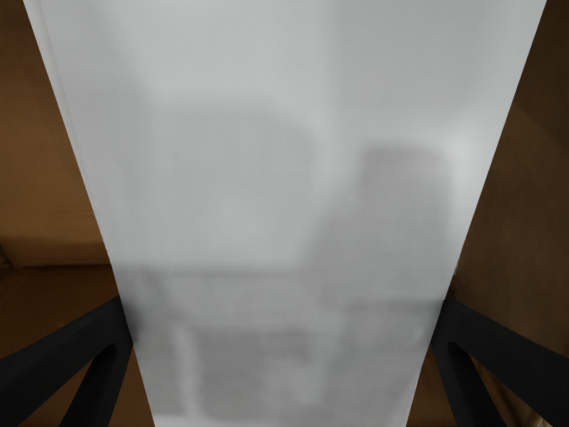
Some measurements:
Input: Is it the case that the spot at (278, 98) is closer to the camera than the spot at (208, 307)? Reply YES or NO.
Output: YES.
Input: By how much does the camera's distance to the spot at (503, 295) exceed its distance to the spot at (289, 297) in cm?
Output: 13.4cm.
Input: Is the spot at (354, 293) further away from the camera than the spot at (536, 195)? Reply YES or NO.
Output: NO.
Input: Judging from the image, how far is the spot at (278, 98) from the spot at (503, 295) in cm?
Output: 23.7cm.
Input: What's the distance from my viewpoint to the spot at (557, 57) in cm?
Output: 18.3cm.
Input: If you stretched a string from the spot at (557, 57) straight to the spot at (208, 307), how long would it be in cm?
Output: 22.1cm.
